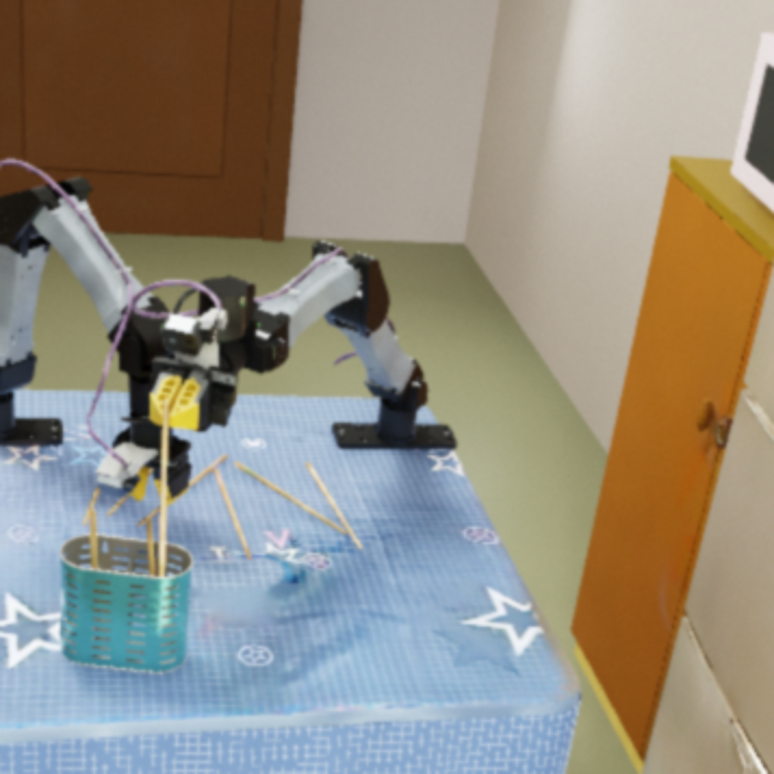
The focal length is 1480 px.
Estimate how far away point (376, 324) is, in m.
2.119
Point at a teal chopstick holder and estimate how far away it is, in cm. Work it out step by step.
Position in the image: (150, 658)
Edges: (120, 669), (126, 537)
Size in the image = √((126 - 120)² + (669 - 537)²) = 132 px
True size ≈ 16.1 cm
Depth = focal length × true size / size in the image = 1480 × 16.1 / 132 = 180.5 cm
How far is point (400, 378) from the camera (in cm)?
230.1
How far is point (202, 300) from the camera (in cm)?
178.6
